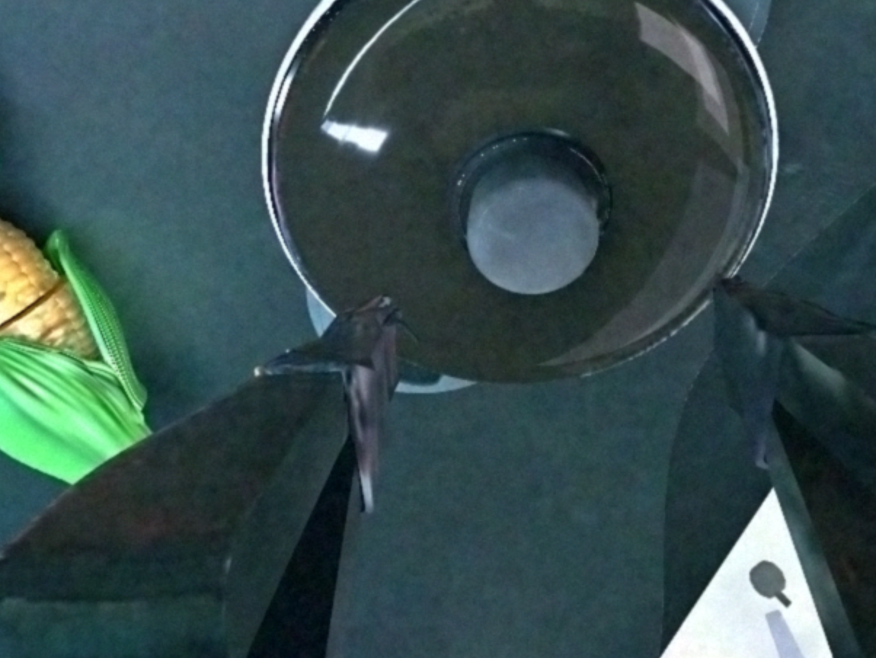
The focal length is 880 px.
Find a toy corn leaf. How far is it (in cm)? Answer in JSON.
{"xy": [112, 351], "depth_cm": 25.7}
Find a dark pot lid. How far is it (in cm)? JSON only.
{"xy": [494, 83], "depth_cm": 17.5}
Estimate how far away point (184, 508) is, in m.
0.076
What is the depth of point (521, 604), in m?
0.361
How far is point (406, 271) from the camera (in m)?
0.196
